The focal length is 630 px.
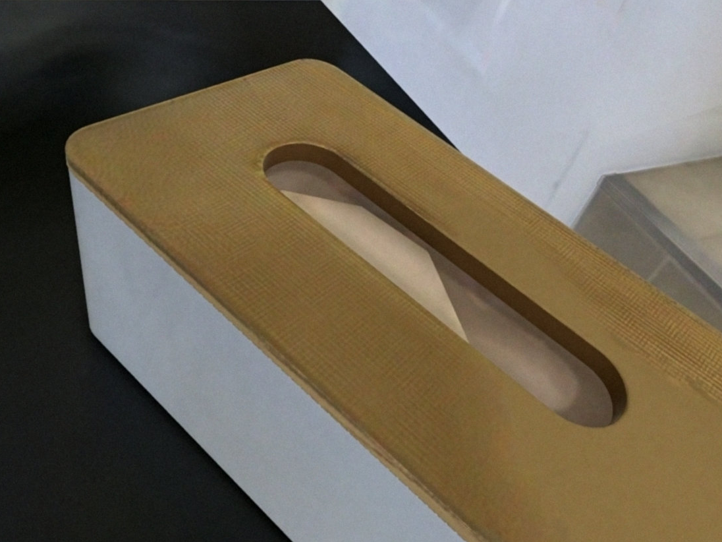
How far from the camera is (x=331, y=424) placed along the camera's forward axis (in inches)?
6.39

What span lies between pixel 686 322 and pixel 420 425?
0.363ft

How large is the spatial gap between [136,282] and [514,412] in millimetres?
124

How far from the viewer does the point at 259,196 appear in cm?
20.2

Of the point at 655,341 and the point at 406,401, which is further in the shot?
the point at 655,341

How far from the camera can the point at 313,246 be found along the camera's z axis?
0.192 m

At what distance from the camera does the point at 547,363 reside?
8.09 inches

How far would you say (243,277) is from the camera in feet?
0.581

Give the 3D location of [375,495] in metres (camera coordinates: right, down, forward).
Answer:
(0.004, 0.059, 0.164)

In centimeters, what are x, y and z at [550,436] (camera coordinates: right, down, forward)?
(5.0, 4.4, 16.5)

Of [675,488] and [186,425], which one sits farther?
[186,425]

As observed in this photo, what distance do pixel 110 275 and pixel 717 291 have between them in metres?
1.011

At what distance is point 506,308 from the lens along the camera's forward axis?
23.0 centimetres

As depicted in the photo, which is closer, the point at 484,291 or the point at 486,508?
the point at 486,508

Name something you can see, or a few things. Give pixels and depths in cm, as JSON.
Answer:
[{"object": "white tissue box", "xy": [346, 490], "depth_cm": 17.4}]

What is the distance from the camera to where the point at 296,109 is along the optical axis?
0.789ft

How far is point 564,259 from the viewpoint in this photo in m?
0.218

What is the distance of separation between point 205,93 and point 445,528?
17.1 centimetres
